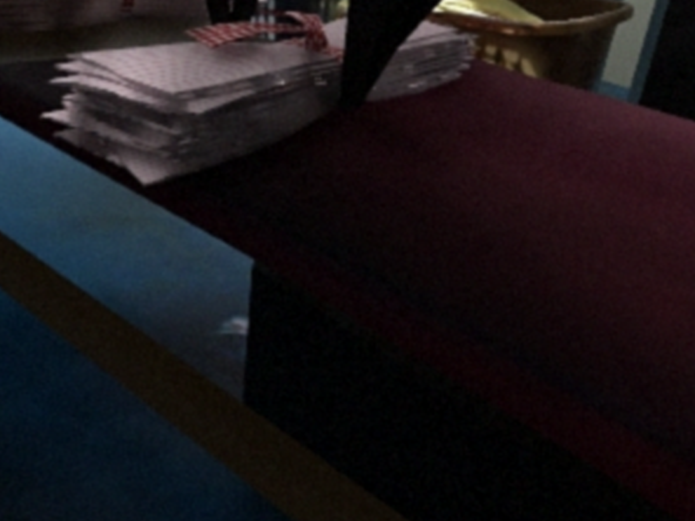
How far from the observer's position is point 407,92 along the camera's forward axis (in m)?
0.41

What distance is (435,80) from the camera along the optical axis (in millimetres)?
434

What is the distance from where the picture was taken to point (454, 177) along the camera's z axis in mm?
312

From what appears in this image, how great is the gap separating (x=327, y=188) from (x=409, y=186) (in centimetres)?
3.5

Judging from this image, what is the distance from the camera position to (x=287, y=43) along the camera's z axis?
0.37 metres

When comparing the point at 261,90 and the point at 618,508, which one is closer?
the point at 261,90

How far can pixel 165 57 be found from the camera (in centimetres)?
30.0

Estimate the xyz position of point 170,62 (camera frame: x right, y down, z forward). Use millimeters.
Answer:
(-71, -80, 298)

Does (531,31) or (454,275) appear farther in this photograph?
(531,31)

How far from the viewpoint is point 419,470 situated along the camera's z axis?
0.52m

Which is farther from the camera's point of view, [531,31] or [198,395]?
[531,31]

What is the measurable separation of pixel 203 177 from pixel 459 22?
77.9 centimetres

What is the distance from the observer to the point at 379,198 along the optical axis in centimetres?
28.2

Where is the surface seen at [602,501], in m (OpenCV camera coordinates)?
(0.146, 0.137, 0.418)

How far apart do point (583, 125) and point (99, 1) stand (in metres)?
0.37

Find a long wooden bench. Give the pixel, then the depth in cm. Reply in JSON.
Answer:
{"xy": [320, 501], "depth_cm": 51.9}

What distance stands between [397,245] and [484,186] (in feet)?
0.25

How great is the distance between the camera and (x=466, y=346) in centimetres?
20.7
